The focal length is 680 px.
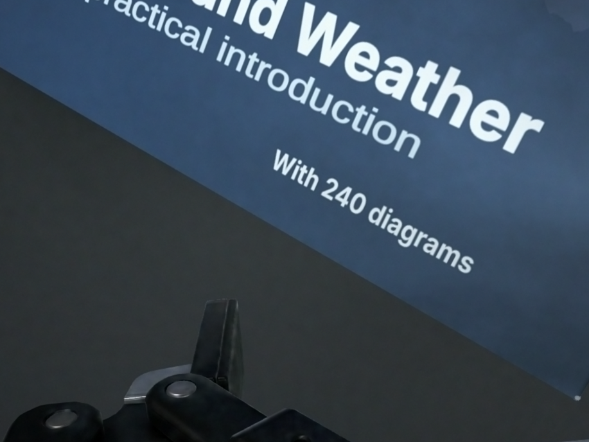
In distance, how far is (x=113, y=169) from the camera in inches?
11.09

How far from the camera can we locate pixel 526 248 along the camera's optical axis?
0.478 feet

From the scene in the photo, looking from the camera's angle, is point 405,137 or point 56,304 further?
point 56,304

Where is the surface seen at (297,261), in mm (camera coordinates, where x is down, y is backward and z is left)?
(18, -312, -2)

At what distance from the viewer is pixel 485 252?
5.88 inches

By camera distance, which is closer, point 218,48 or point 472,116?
point 472,116

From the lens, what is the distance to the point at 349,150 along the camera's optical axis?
16.0cm

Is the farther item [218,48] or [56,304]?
[56,304]

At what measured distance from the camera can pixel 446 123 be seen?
15.1 centimetres

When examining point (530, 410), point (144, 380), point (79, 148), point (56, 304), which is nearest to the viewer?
point (144, 380)

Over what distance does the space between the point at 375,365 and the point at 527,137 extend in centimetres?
21.7

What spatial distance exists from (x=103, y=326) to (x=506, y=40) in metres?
0.225

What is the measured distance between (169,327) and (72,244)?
0.058 metres

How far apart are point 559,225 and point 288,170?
0.209 ft

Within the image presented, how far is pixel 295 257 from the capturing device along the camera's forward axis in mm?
311

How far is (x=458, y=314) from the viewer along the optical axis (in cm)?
15.3

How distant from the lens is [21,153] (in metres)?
0.273

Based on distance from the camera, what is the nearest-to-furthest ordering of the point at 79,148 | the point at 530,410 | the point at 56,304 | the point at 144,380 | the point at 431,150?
the point at 144,380, the point at 431,150, the point at 79,148, the point at 56,304, the point at 530,410

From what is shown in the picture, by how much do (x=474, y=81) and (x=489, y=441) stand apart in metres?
0.282

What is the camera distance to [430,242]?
0.506ft

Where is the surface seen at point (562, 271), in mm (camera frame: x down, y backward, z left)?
(11, -143, -57)

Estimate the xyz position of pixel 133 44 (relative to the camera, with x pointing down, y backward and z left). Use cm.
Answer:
(-4.7, -18.3, 4.3)

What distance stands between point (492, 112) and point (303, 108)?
4.4cm
